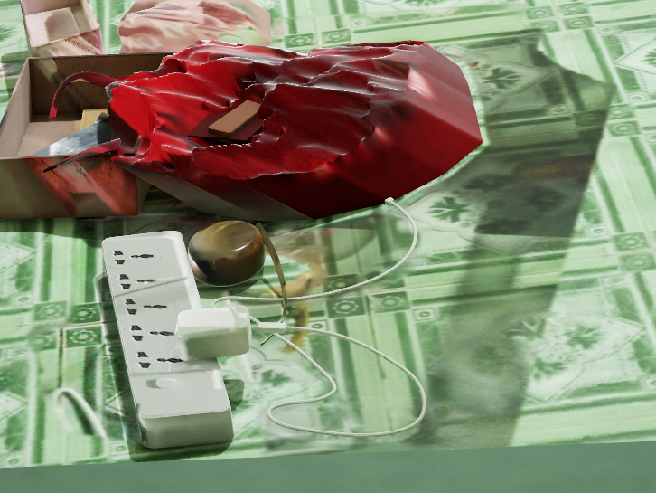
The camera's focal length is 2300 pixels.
the white charger end-to-end length:
8 centimeters
the white charger est. width:
5 centimeters
